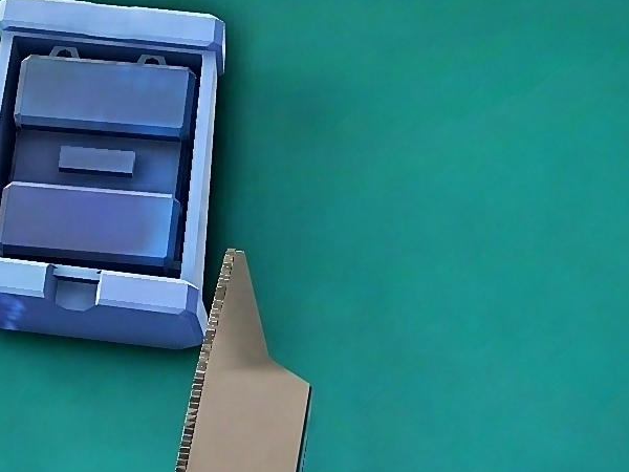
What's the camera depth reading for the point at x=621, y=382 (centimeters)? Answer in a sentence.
I'd say 46.2 centimeters.
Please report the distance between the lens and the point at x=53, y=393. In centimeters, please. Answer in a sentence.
The depth is 46.2 centimeters.
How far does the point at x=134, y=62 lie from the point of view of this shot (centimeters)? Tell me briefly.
Estimated at 47.2 centimeters.
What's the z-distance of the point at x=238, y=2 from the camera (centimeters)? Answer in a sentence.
The camera is 48.5 centimeters from the point at x=238, y=2.
